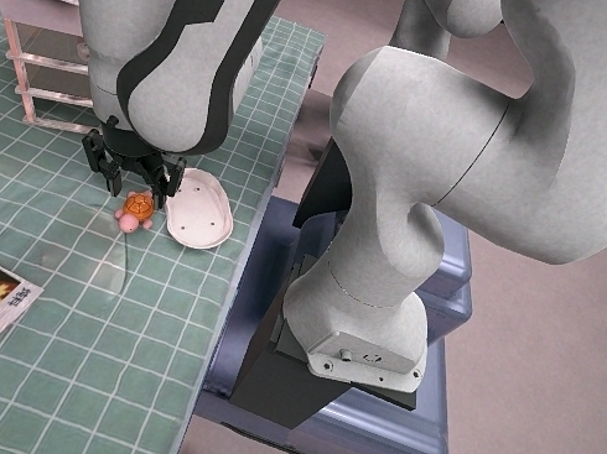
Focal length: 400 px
farther from lens, the spot at pixel (108, 330) or the white tray at (201, 217) - the white tray at (201, 217)
closer to viewer the spot at pixel (269, 82) vs the turtle toy at (144, 202) - the turtle toy at (144, 202)
depth reading for the spot at pixel (540, 100) - 11.2in
the spot at pixel (315, 187) depth from viewpoint - 40.1in
the spot at pixel (259, 99) depth (from camera) - 35.1in
front-most of the spot at pixel (363, 419), the spot at pixel (87, 110) - the spot at pixel (87, 110)
Euclidean distance the turtle toy at (144, 202) to the white tray at (201, 217) - 3.7in
